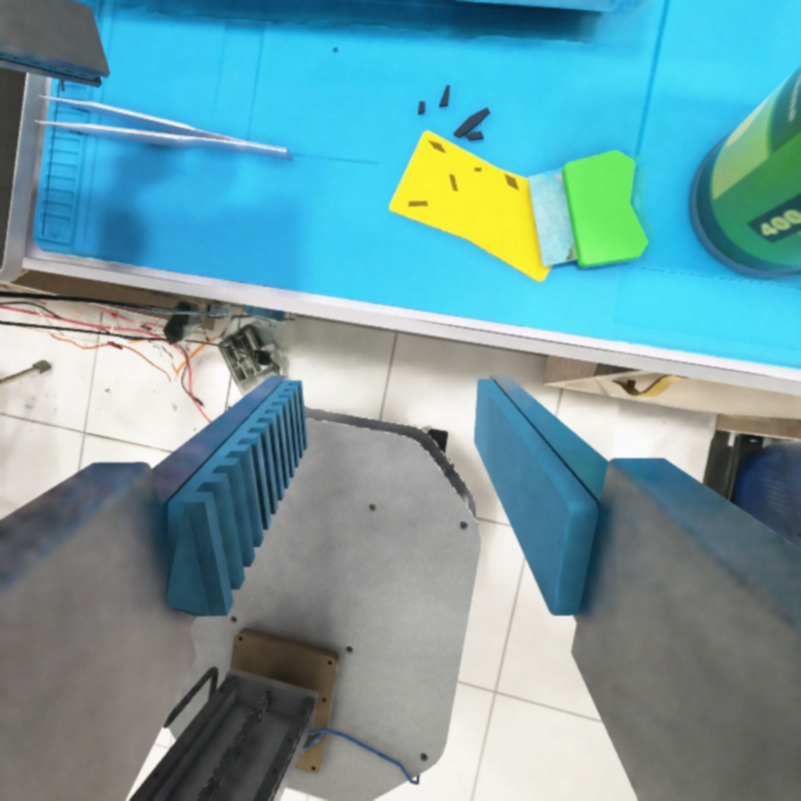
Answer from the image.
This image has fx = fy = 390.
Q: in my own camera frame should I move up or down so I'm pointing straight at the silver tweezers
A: Up.
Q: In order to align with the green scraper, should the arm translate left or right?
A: Right.
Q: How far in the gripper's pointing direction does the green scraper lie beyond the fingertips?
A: 8.5 centimetres.
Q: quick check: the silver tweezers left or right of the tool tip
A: Left.
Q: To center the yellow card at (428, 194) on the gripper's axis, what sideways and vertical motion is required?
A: Right by 1.6 centimetres, up by 6.0 centimetres.
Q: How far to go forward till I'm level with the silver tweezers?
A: 11.9 centimetres.
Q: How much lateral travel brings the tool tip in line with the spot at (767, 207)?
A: Right by 11.9 centimetres.
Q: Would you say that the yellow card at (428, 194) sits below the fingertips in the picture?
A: No.
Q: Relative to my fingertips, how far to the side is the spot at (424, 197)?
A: Right by 1.5 centimetres.
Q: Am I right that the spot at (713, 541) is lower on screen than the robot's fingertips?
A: Yes.
